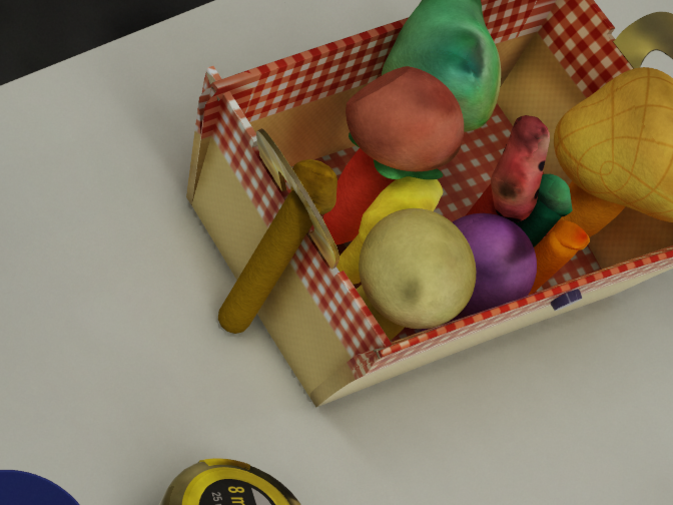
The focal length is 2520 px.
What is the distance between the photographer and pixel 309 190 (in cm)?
123.6

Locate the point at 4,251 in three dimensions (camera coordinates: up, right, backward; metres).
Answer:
(0.000, -0.172, -1.310)

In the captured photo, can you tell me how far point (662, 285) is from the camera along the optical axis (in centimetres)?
146.0

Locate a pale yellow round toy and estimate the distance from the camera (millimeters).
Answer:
(406, 288), 1231 millimeters

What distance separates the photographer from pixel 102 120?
54.35 inches

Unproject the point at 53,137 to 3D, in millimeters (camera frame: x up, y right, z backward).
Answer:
(62, -152, -1362)

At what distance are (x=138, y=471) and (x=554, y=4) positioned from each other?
1.236 feet

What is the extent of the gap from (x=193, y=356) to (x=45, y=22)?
1146mm

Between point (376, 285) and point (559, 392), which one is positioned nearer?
point (376, 285)

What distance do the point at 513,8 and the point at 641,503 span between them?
0.285m

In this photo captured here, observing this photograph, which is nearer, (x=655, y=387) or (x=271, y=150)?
(x=271, y=150)

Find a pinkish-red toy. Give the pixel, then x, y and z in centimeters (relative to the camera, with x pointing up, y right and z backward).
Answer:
(514, 174), at (4.0, 9.2, -130.1)

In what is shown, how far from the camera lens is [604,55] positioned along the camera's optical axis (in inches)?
55.97

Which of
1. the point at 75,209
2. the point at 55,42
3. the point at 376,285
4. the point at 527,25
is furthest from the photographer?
the point at 55,42

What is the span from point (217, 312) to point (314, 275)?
88mm

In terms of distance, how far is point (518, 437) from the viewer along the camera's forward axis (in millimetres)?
1363

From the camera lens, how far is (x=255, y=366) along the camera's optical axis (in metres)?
1.327

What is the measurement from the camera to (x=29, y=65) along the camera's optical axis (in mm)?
2375

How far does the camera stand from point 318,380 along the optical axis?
4.295 ft
